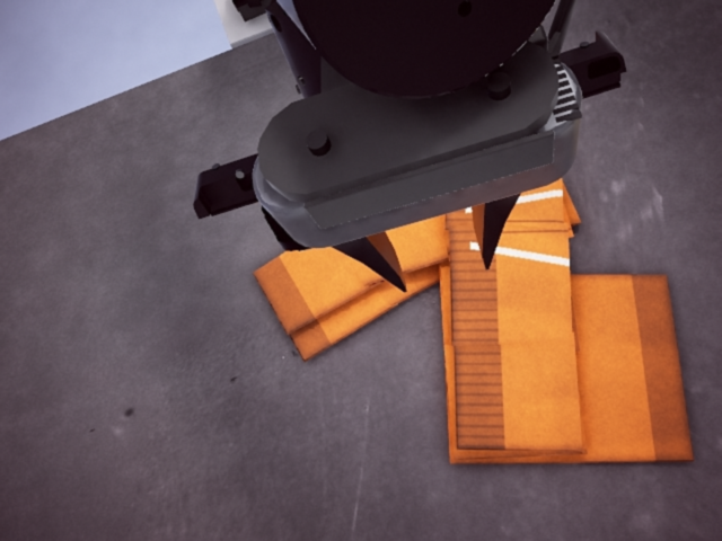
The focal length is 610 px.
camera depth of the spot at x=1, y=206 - 53.2 cm
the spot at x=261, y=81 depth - 52.2 cm
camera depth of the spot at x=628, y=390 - 41.5 cm
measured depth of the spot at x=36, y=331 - 49.9 cm
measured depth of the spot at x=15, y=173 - 53.8 cm
